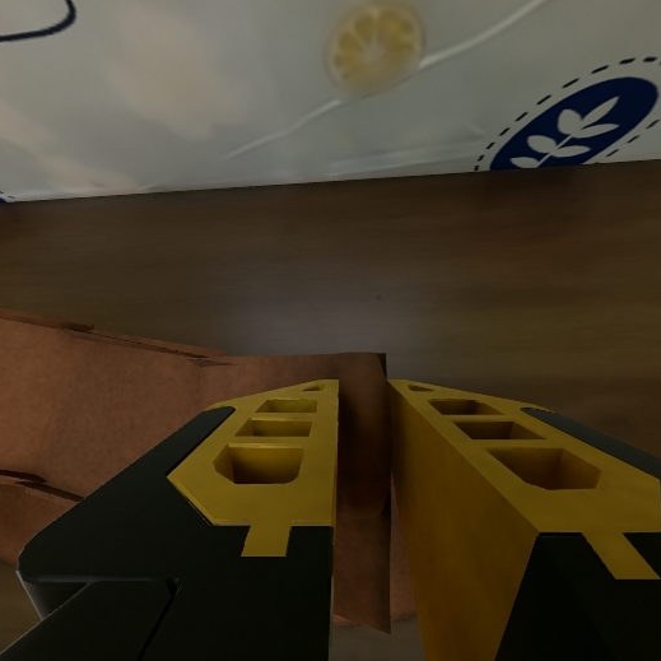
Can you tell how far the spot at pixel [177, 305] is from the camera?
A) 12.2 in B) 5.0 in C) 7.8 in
A

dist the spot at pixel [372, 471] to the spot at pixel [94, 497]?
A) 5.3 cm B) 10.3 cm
A

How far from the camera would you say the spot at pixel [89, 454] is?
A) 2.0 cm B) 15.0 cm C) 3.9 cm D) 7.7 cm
B

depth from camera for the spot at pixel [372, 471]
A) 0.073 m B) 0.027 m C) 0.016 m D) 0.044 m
A

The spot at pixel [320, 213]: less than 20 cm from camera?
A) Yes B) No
B

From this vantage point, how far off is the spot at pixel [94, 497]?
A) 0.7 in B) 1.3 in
B

